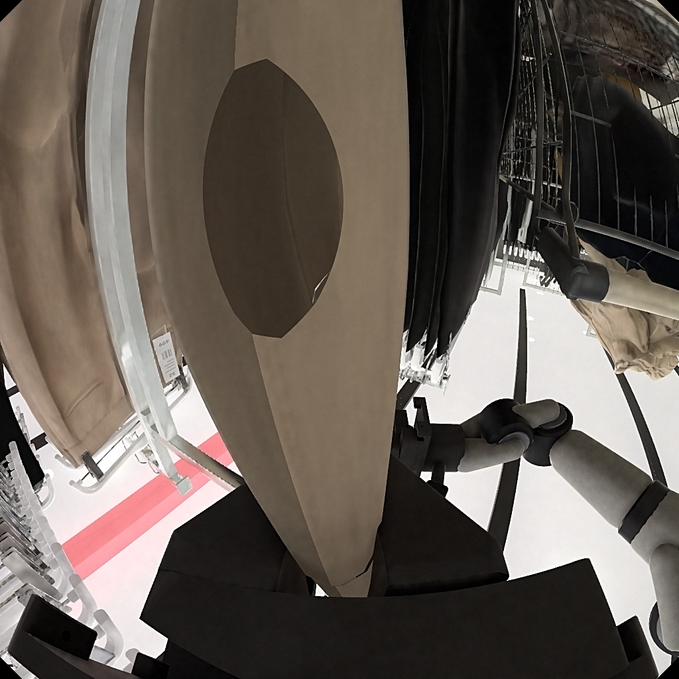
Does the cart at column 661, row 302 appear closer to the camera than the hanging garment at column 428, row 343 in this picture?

yes

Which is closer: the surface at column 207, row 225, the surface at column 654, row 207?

the surface at column 207, row 225

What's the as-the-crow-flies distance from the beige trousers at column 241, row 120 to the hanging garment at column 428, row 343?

around 414 mm

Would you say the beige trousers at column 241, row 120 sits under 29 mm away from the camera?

no

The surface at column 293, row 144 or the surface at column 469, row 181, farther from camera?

the surface at column 469, row 181

